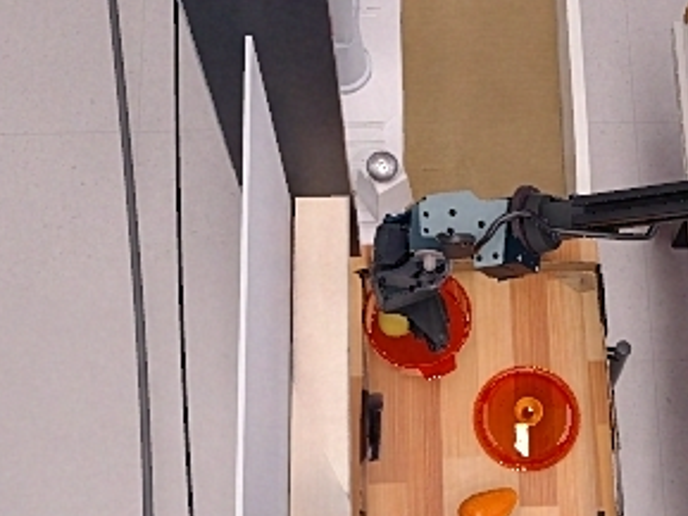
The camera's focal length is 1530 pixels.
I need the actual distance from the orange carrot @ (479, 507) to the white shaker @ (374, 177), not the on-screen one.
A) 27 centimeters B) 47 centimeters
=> A
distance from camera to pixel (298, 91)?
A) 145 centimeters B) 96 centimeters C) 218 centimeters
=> B
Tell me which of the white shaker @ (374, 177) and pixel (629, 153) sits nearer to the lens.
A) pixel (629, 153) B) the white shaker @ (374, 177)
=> B
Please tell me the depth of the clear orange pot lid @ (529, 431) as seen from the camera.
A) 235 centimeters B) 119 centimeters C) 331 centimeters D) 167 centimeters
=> B
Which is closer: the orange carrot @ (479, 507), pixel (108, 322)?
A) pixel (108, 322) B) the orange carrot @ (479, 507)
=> B
